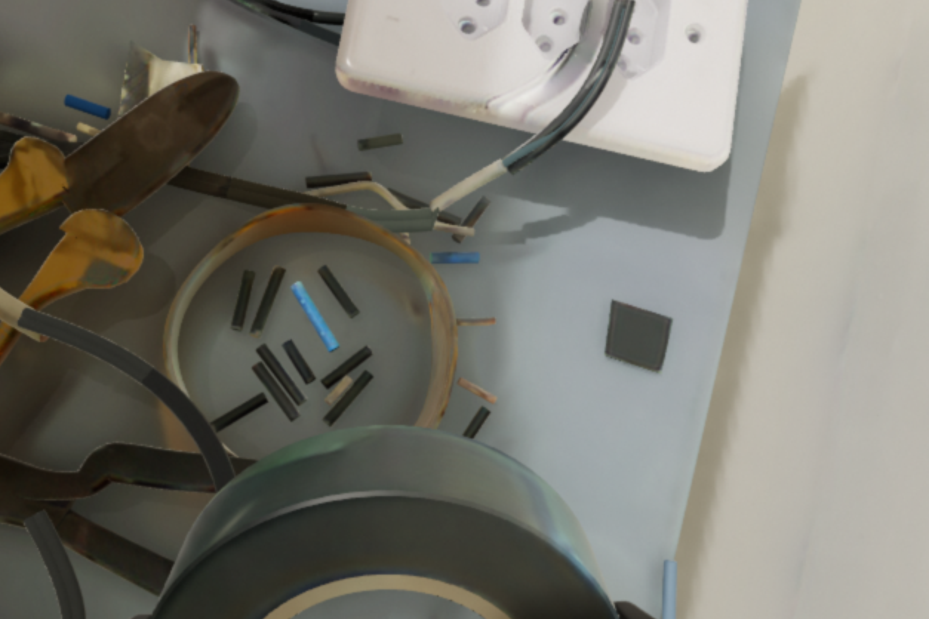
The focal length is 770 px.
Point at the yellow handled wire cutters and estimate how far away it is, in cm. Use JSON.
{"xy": [120, 172], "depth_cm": 21.5}
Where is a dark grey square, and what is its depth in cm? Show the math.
Location: (637, 342)
Edge pixels: (607, 327), (668, 346)
Size in pixels = √((668 - 607)² + (346 - 327)²) = 64 px
True size ≈ 2.1 cm
Distance from the camera = focal length × true size / size in pixels = 770 × 2.1 / 64 = 25.3 cm
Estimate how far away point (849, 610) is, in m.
0.462
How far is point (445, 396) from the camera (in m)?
0.219
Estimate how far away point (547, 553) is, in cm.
9.2
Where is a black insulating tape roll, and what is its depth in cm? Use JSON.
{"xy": [402, 498], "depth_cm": 8.9}
